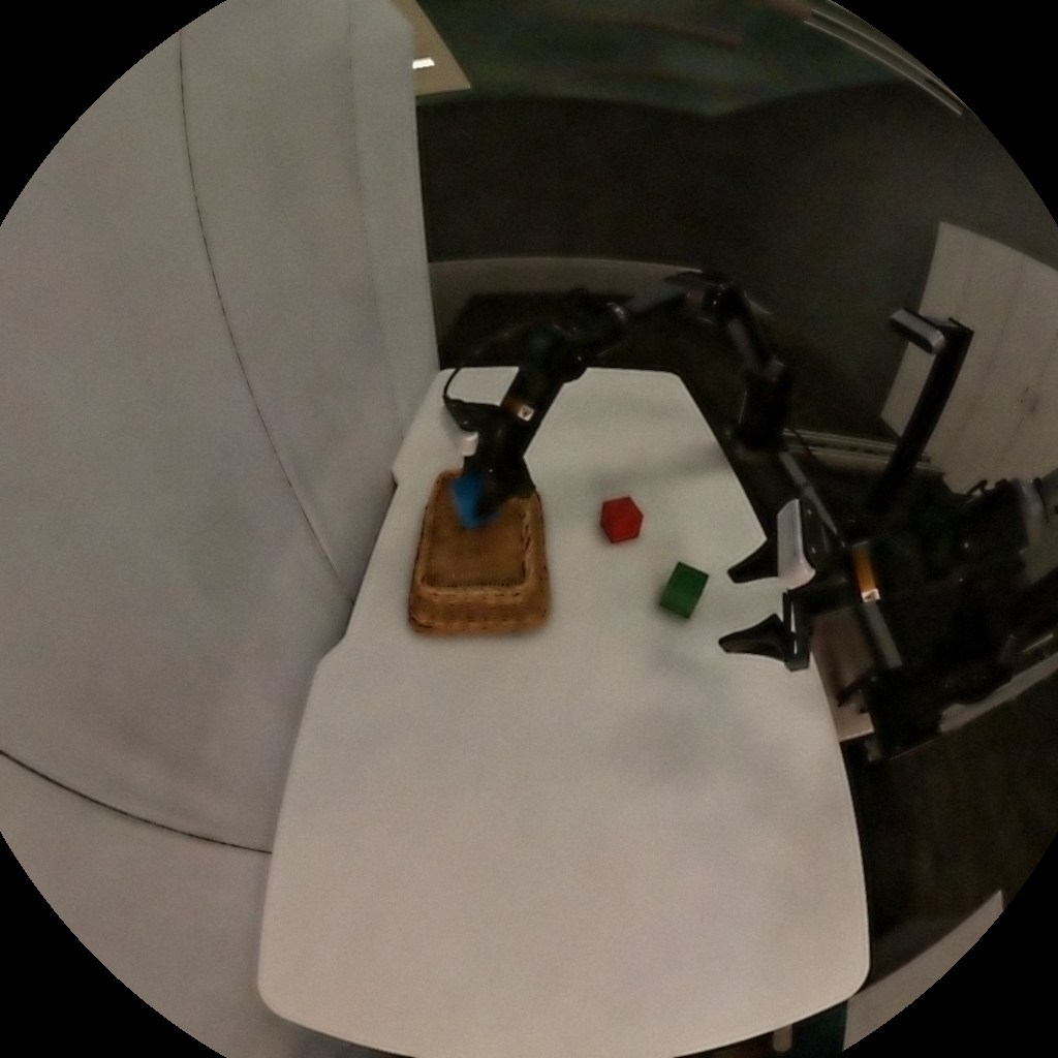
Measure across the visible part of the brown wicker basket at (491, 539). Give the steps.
True size ~ 19.3 cm
Edges: (416, 552), (546, 552)
Size in the image = 546 - 416 = 130 px
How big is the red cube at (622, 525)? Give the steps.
True size ~ 6.9 cm
Edges: (616, 499), (626, 541)
Size in the image = sqrt((626 - 616)**2 + (541 - 499)**2) = 43 px
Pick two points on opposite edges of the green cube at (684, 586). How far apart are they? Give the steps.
True size ~ 6.8 cm
Edges: (673, 612), (694, 567)
Size in the image = sqrt((694 - 673)**2 + (612 - 567)**2) = 50 px
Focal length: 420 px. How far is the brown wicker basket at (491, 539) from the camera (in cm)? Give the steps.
Distance = focal length * true size / size in the image = 420 * 19.3 / 130 = 62.4 cm
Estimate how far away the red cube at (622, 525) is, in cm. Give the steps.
Distance = focal length * true size / size in the image = 420 * 6.9 / 43 = 67.4 cm
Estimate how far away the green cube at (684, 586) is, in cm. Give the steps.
Distance = focal length * true size / size in the image = 420 * 6.8 / 50 = 57.1 cm
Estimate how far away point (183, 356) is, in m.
0.255
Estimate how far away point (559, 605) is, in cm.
57.4
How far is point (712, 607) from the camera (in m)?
0.563
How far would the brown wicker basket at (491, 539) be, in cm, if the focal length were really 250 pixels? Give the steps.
Distance = focal length * true size / size in the image = 250 * 19.3 / 130 = 37.1 cm
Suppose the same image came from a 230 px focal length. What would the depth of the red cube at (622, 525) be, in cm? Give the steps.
Distance = focal length * true size / size in the image = 230 * 6.9 / 43 = 36.9 cm
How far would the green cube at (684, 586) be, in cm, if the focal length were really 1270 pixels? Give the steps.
Distance = focal length * true size / size in the image = 1270 * 6.8 / 50 = 172.7 cm
